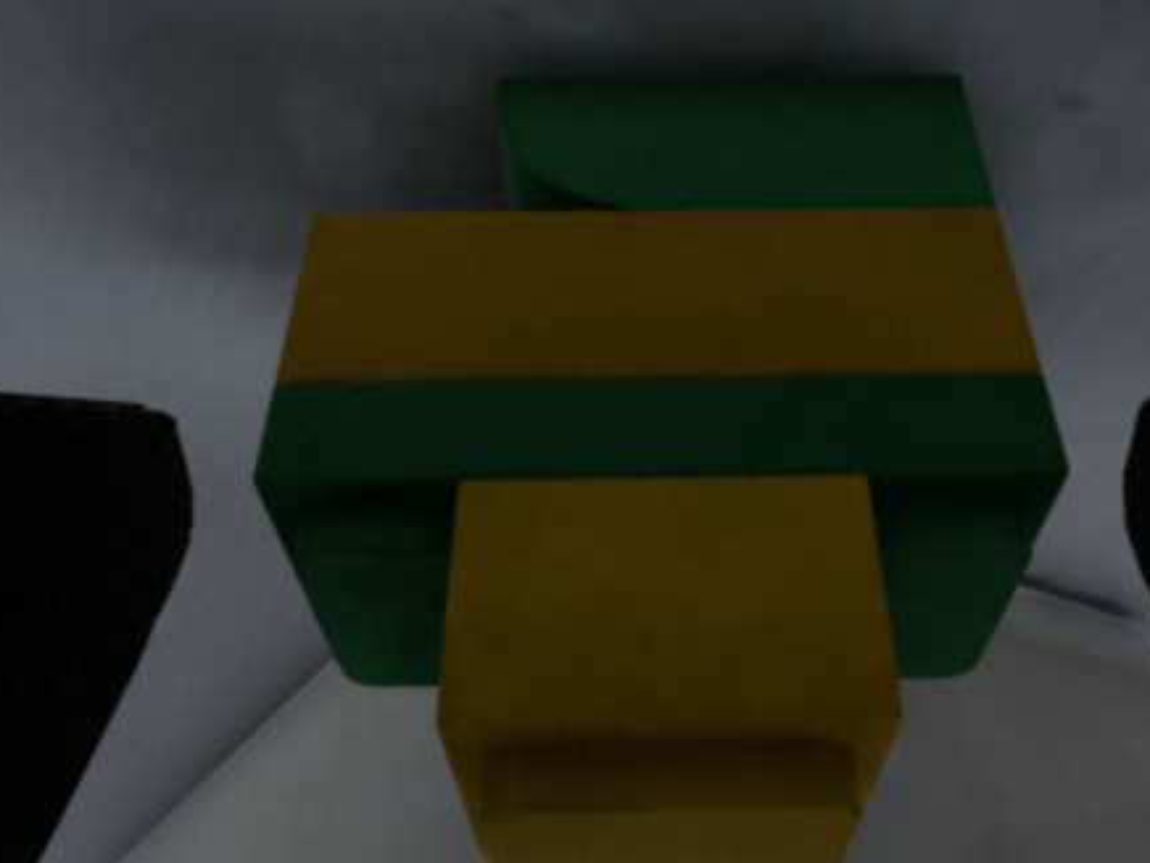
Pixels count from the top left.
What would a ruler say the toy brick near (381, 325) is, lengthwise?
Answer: 2.5 in.
